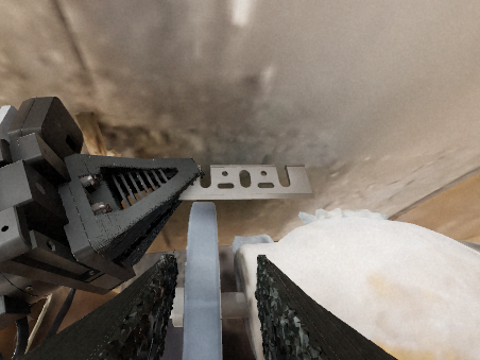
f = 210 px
To grasp the surface at column 89, row 118, the jaws have to slide left.
The slotted metal plate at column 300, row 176 is at a depth of 15 centimeters.
The gripper's vertical error to the surface at column 12, row 188, expressed in its own frame, is 3 centimeters up.
